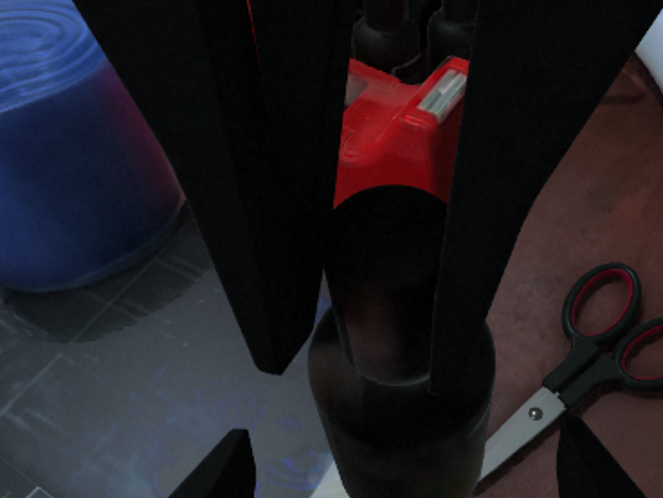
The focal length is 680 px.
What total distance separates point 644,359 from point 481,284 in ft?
0.784

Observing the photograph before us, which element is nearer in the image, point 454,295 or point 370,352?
point 454,295

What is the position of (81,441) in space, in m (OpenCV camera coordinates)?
(-0.095, 0.074, 0.283)

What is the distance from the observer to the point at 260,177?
7.5 centimetres

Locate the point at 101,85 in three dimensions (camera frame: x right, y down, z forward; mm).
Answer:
(-89, -64, 281)

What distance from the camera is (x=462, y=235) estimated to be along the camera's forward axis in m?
0.069

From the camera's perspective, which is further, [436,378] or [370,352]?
[370,352]

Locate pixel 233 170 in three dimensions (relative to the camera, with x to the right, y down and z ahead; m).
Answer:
(-0.010, -0.008, 0.070)

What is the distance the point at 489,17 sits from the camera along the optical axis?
0.176 ft

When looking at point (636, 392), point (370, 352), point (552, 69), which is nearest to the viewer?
point (552, 69)

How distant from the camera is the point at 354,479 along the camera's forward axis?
14.1 cm

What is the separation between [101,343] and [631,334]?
8.91 inches

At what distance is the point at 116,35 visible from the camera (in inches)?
2.49

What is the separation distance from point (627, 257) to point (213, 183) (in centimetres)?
28.4

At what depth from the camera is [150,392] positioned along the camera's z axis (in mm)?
293

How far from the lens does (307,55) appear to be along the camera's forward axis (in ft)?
0.311

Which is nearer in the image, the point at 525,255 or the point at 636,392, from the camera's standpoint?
the point at 636,392

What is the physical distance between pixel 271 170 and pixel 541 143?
3.1 centimetres

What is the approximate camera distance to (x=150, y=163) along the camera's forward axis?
1.056 feet

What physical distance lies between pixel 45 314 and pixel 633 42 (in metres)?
0.313

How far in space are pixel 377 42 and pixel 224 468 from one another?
0.265 metres

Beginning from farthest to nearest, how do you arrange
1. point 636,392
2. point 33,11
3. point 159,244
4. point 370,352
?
1. point 159,244
2. point 33,11
3. point 636,392
4. point 370,352

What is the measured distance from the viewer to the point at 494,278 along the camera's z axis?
72mm
